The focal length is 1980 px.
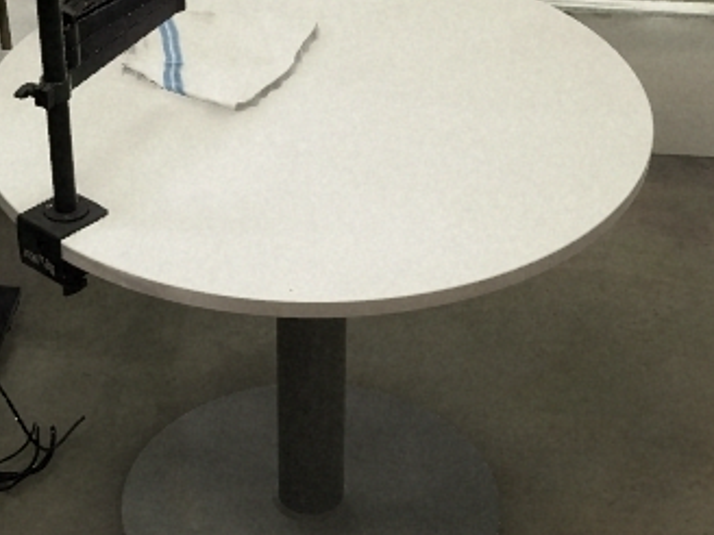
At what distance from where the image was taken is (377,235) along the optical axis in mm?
2400

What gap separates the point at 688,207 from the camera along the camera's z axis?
3772 millimetres

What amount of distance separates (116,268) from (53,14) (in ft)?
1.006

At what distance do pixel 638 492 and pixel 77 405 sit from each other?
919mm

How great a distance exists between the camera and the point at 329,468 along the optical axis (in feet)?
9.719

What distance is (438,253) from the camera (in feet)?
7.781

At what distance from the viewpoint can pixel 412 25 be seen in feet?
9.338

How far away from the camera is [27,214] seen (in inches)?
95.11

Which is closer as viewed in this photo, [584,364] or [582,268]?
[584,364]

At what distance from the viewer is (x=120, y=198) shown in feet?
8.065

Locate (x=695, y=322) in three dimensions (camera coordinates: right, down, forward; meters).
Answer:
(0.592, 0.097, 3.466)

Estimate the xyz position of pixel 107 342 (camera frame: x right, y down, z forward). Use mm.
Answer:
(-426, 128, 3383)

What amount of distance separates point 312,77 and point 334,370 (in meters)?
0.435

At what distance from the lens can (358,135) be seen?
2591 millimetres

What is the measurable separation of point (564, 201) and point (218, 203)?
0.430 meters

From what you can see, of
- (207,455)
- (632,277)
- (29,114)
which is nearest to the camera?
(29,114)
